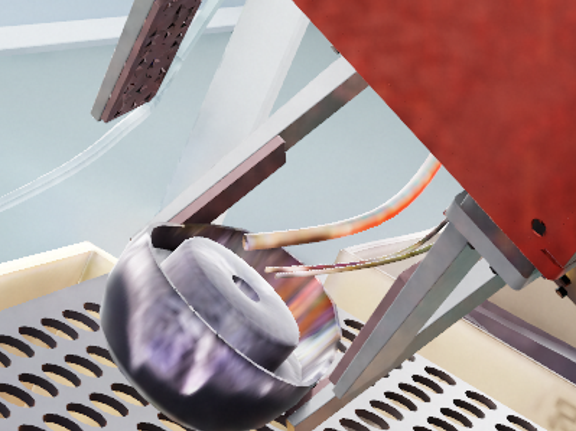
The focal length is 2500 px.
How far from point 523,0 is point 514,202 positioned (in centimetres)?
5.2

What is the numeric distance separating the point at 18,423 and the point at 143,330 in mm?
136

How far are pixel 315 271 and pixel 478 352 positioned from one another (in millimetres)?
636

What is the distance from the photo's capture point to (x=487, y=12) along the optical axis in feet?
1.781

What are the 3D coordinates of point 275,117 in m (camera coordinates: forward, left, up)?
(0.754, 0.004, 0.030)

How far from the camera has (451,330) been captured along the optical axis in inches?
54.03

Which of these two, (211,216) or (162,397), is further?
(211,216)

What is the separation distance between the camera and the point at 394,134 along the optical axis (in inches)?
100.63

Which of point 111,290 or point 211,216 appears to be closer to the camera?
point 111,290

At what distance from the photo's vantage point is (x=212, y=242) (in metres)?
0.735

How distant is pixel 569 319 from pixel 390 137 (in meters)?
0.874

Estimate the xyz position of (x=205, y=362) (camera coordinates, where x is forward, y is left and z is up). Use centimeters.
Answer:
(69.6, 2.3, -4.1)

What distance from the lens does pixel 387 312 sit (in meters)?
0.632

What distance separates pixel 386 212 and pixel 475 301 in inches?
1.66

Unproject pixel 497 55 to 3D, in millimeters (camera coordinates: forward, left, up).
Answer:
(546, -46, 35)

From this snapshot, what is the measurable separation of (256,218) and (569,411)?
0.704 meters

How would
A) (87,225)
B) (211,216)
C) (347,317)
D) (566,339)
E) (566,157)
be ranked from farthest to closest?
(87,225) > (566,339) > (347,317) > (211,216) > (566,157)

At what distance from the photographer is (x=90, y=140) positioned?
6.705 ft

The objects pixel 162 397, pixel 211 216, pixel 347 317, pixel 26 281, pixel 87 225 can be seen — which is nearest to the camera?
pixel 162 397

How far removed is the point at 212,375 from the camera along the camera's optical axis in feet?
2.288

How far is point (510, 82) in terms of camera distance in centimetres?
54.7

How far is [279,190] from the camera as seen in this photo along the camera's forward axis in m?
2.141

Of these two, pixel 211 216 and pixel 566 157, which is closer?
pixel 566 157
